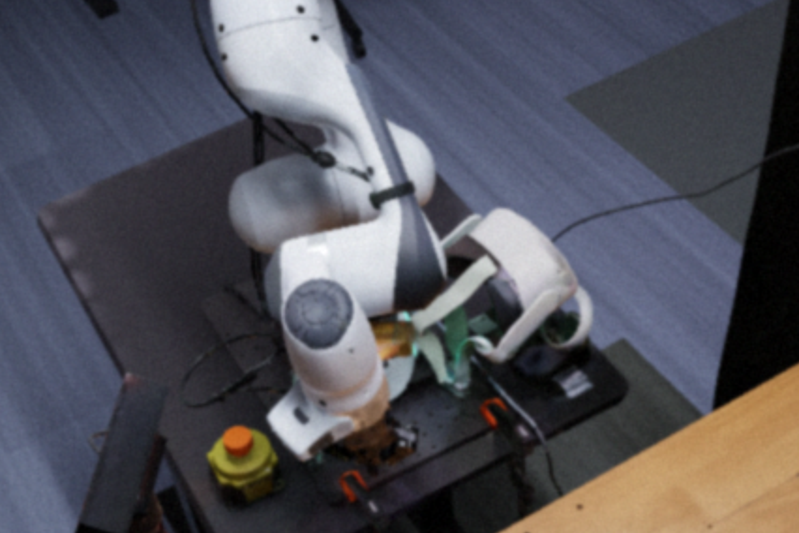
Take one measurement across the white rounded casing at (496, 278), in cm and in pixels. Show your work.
Actual size ≈ 23.1 cm
Edges: (423, 352), (541, 234)
Size in pixels = √((541 − 423)² + (352 − 234)²) = 167 px
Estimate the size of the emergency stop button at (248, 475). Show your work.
Actual size ≈ 10.9 cm
Edges: (226, 431), (261, 500)
Size in pixels = √((261 − 226)² + (500 − 431)²) = 77 px
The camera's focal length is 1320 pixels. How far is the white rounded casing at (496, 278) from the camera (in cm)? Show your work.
Depth = focal length × actual size ÷ size in pixels = 1320 × 23.1 ÷ 167 = 182.6 cm
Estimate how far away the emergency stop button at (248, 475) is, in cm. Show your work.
Depth = focal length × actual size ÷ size in pixels = 1320 × 10.9 ÷ 77 = 186.9 cm
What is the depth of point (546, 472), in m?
2.815
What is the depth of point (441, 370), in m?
1.852
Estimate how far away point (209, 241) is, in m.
2.158
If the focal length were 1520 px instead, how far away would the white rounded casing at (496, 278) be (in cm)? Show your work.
Depth = focal length × actual size ÷ size in pixels = 1520 × 23.1 ÷ 167 = 210.3 cm
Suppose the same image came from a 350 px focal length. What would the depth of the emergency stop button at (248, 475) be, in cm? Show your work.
Depth = focal length × actual size ÷ size in pixels = 350 × 10.9 ÷ 77 = 49.5 cm
